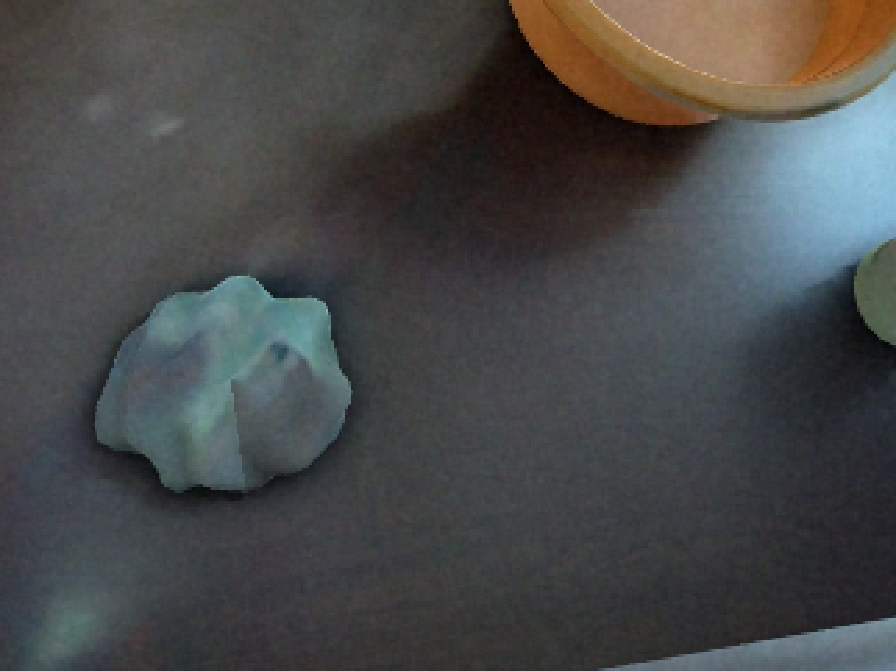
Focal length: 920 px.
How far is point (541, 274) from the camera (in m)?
0.586
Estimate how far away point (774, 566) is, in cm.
58.1
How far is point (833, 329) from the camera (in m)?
0.633
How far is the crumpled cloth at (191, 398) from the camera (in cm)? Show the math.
Real size: about 13.5 cm
Edge pixels: (95, 429), (336, 353)
Apparent size = sqrt((336 - 95)^2 + (429 - 353)^2) = 253 px
Distance = focal length * real size / apparent size = 920 * 13.5 / 253 = 49.1 cm
